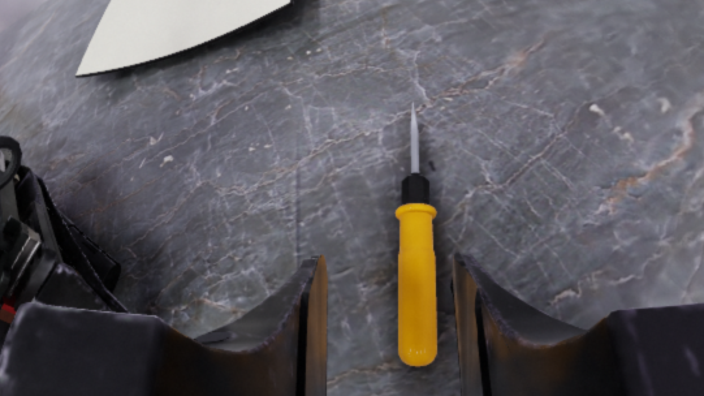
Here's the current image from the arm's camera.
1. Report fingertip-to-spot at pixel <620, 39> range. (in centimetres)
21.7
2. Compute the distance between the fingertips and the spot at pixel <147, 284>. (in centimetres)
16.8
